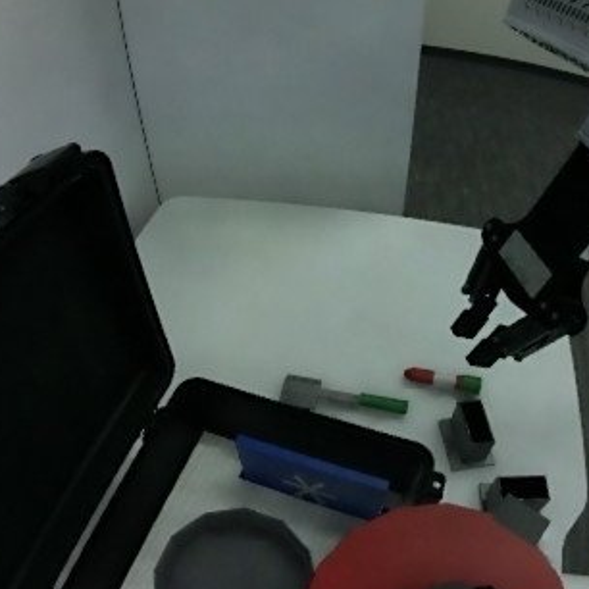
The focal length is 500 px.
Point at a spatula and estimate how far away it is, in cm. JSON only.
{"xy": [305, 395], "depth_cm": 50.8}
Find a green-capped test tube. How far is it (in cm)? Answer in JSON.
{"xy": [422, 376], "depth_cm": 51.9}
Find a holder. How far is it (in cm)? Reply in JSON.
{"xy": [472, 426], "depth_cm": 48.5}
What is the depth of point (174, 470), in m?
0.418
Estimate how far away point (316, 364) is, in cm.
54.9
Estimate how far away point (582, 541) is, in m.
1.113
